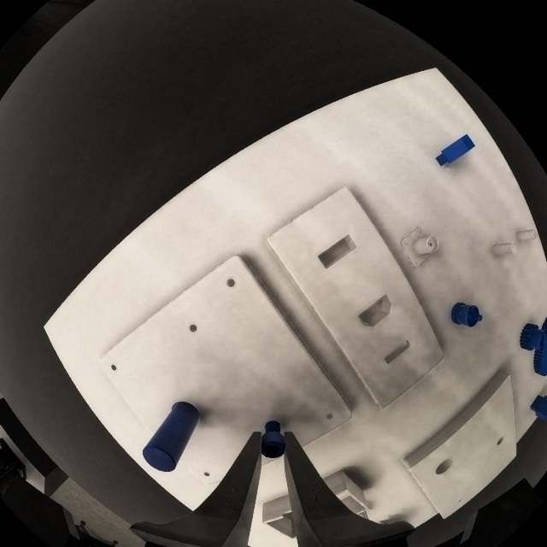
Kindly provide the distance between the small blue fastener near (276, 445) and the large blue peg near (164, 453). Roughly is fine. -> About 0.05m.
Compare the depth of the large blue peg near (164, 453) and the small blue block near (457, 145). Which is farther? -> The small blue block.
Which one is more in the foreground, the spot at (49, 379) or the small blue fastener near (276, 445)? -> The small blue fastener near (276, 445).
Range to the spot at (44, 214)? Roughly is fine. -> About 0.13m.
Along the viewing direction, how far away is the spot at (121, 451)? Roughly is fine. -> About 0.13m.
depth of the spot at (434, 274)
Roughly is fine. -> About 0.12m.
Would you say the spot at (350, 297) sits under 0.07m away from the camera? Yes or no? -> No.
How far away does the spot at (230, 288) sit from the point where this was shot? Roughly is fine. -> About 0.12m.
